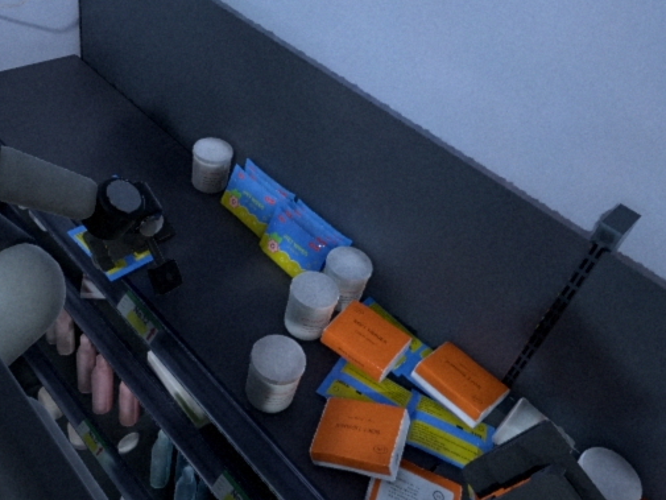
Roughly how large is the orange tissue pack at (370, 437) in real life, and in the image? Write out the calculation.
Physical size ≈ 11.2 cm
Opposite edges: (317, 426), (403, 445)
Size in the image = √((403 - 317)² + (445 - 426)²) = 88 px
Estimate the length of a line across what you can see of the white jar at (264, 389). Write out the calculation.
Physical size ≈ 6.5 cm
Opposite edges: (246, 385), (292, 397)
Size in the image = √((292 - 246)² + (397 - 385)²) = 48 px
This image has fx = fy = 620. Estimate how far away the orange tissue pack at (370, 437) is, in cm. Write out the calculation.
Depth = focal length · physical size / size in the image = 620 · 11.2 / 88 = 78.9 cm
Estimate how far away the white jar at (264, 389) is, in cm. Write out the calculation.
Depth = focal length · physical size / size in the image = 620 · 6.5 / 48 = 84.0 cm
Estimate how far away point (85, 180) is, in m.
0.75
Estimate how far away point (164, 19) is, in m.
1.22
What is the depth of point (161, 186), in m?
1.19
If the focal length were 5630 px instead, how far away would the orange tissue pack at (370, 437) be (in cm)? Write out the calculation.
Depth = focal length · physical size / size in the image = 5630 · 11.2 / 88 = 716.5 cm
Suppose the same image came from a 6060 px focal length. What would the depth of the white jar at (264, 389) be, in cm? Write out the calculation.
Depth = focal length · physical size / size in the image = 6060 · 6.5 / 48 = 820.6 cm
